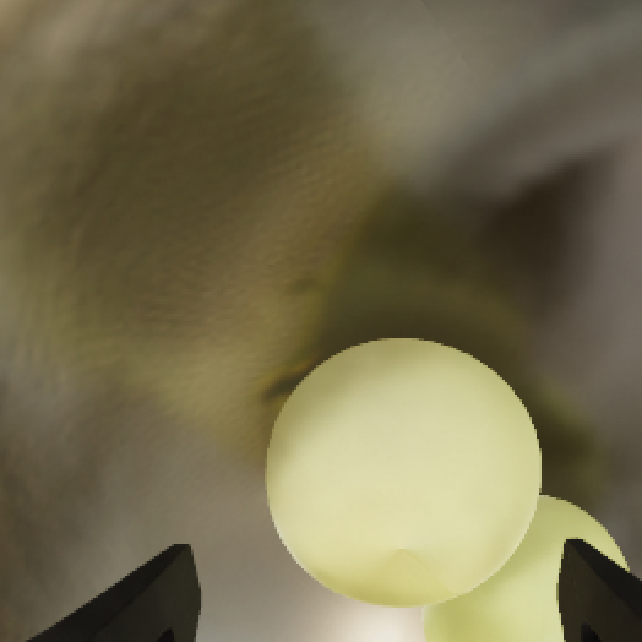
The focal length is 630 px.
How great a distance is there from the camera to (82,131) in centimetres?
8.3

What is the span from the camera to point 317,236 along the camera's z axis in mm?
124

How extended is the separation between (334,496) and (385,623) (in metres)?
0.089

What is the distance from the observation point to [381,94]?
105mm

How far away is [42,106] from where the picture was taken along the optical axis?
0.075 m

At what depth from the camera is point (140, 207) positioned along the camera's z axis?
10.0 centimetres

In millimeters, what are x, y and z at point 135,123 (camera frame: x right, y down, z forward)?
(-22, -24, 88)

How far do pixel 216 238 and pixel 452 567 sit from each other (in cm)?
7.2

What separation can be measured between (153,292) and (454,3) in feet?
0.208

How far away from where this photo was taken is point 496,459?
0.108 meters

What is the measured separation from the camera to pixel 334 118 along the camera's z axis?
10.6 centimetres

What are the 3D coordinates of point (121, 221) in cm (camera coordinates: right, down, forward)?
(-2.8, -1.3, 9.9)

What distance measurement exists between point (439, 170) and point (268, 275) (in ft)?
0.123

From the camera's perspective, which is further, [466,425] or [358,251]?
[358,251]

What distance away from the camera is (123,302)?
11.0cm
